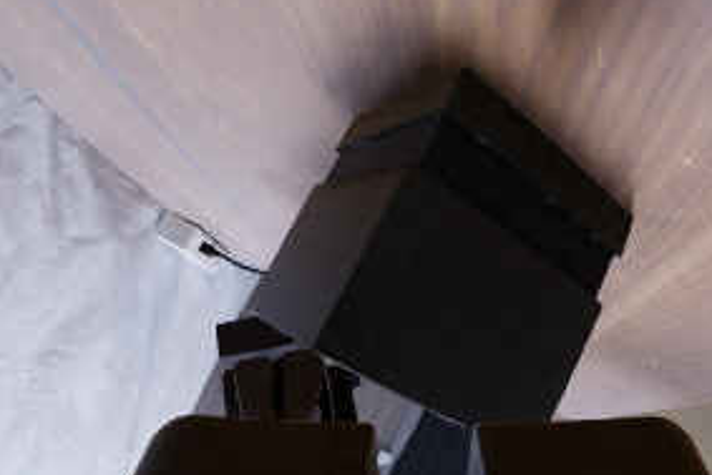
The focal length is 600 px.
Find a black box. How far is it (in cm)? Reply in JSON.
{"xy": [431, 300], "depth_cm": 17.1}
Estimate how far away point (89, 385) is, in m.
0.854
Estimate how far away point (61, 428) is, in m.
0.823
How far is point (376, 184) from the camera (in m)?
0.181
